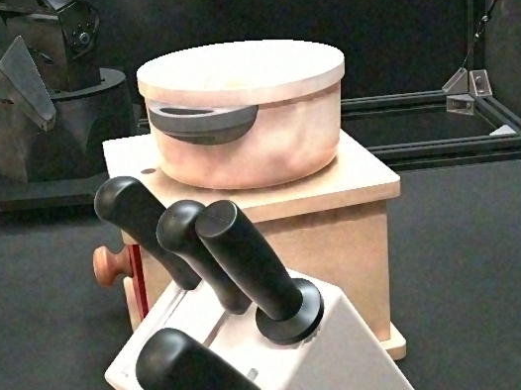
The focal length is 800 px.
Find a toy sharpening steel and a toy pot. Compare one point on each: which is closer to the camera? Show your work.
Toy sharpening steel: at (259, 270), depth ≈ 24.0 cm
Toy pot: at (240, 149), depth ≈ 40.7 cm
Compare the depths: 24.0 < 40.7
Closer: toy sharpening steel
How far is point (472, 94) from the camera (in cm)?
88.6
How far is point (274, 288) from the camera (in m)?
0.247
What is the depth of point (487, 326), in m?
0.484
